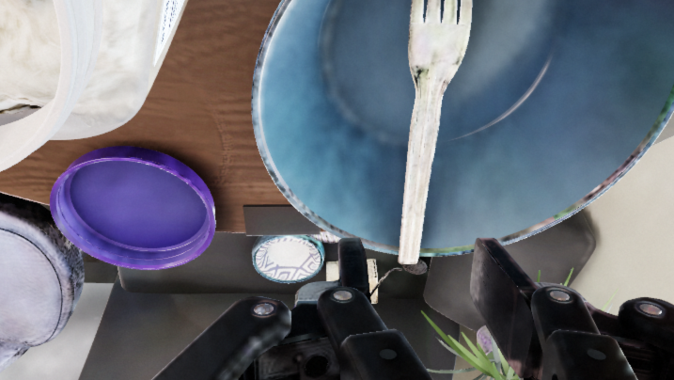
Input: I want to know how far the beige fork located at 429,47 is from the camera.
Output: 22.0 cm
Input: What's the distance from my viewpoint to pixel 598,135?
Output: 24.3 cm
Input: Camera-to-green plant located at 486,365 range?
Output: 114.0 cm
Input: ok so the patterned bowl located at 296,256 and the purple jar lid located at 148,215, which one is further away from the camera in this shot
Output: The patterned bowl
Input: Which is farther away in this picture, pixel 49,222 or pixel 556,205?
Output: Pixel 49,222
